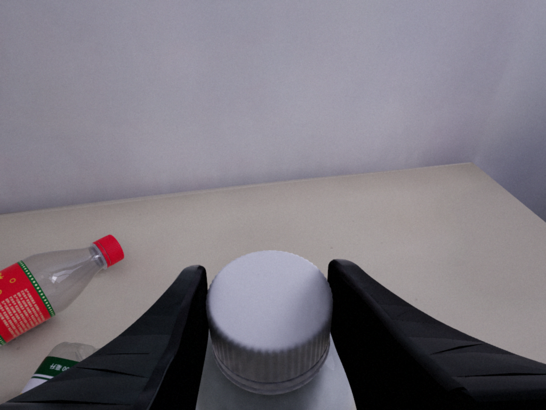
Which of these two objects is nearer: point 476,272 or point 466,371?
point 466,371

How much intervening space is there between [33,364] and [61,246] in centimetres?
14.0

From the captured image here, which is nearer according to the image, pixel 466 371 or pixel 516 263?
pixel 466 371

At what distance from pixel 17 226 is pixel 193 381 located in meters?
0.44

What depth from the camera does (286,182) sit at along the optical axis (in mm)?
546

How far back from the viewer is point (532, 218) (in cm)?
53.4

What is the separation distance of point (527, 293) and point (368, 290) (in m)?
0.44

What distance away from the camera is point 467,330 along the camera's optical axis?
1.238 ft

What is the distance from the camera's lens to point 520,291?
42.4cm

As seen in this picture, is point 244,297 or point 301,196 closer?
point 244,297

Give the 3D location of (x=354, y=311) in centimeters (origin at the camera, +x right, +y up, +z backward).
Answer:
(2.1, -2.7, -9.3)

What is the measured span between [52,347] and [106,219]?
0.17m

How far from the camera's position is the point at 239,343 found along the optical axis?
0.317 feet

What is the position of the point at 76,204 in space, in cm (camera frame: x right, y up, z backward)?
(-25.5, 0.0, -46.8)

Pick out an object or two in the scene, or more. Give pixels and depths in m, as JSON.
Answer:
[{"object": "clear soda bottle", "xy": [40, 278], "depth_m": 0.313}]

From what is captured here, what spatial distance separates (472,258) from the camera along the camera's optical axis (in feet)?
1.50

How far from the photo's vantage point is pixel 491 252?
1.544 ft

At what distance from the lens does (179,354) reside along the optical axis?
69 millimetres
